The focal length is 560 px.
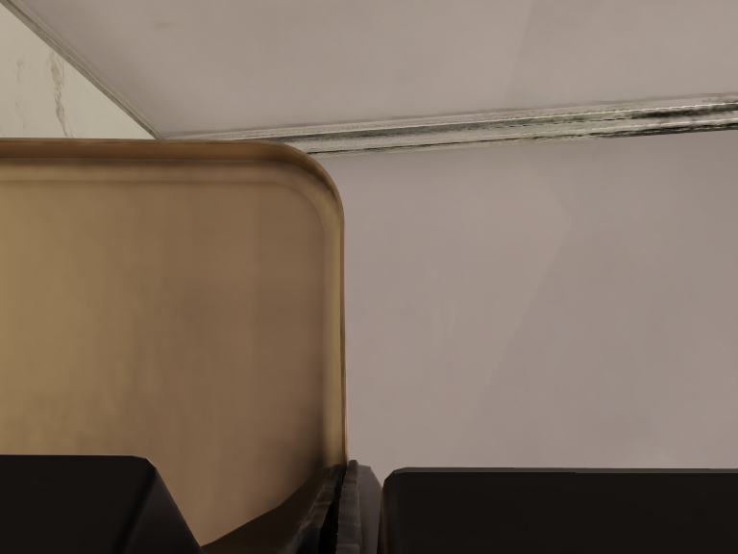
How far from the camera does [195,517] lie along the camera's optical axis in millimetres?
139

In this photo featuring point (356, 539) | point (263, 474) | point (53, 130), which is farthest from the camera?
point (53, 130)

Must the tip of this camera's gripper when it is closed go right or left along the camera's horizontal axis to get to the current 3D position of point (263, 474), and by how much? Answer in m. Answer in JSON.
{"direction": "left", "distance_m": 0.020}

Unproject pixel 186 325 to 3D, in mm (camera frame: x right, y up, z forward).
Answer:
(-49, -13, 151)

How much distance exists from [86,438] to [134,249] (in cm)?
5.1

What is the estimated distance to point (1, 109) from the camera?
40.4 cm

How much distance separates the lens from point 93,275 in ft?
0.507

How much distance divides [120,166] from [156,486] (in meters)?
0.153

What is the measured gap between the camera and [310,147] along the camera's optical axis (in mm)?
676

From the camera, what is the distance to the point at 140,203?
0.160 meters

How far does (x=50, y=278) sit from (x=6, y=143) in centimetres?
3.9

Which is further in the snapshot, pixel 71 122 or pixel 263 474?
pixel 71 122

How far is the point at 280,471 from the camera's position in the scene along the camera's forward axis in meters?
0.142

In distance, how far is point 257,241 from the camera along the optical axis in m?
0.157

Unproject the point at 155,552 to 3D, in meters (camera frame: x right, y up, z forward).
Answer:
(-0.011, -0.014, 0.028)

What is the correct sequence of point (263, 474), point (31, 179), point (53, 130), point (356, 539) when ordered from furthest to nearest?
point (53, 130) → point (31, 179) → point (263, 474) → point (356, 539)

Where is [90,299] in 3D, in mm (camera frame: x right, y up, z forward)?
(-76, -6, 153)

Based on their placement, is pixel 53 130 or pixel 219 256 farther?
pixel 53 130

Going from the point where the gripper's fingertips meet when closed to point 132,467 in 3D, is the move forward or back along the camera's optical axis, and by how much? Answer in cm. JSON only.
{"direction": "back", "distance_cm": 10.3}

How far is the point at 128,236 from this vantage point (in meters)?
0.157

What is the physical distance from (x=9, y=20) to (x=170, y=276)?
38.6 cm

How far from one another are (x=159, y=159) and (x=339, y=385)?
0.272 ft

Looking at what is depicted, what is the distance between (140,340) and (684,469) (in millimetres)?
145

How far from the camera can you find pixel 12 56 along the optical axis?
16.41 inches

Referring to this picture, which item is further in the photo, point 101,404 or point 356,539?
point 101,404

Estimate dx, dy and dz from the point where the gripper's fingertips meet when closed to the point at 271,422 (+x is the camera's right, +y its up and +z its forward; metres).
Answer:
(-0.019, 0.005, 0.014)

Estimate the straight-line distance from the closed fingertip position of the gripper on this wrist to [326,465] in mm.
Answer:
13
